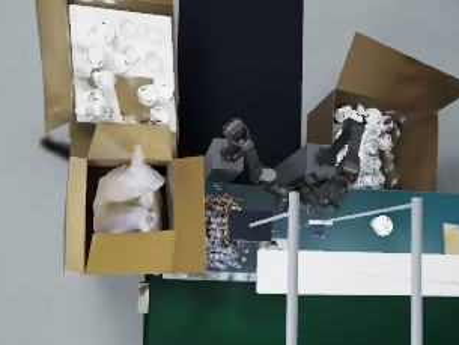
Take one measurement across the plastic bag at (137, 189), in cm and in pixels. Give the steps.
Real size ≈ 26.9 cm
Endpoints: (98, 189), (159, 189)
Apparent size = 159 − 98 = 61 px
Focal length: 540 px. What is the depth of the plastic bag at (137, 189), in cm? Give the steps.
Depth = focal length × real size ÷ apparent size = 540 × 26.9 ÷ 61 = 238.1 cm
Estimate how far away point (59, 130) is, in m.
3.064
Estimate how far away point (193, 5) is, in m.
3.232
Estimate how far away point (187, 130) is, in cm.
317.6
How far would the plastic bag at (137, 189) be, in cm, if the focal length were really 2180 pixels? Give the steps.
Depth = focal length × real size ÷ apparent size = 2180 × 26.9 ÷ 61 = 961.3 cm
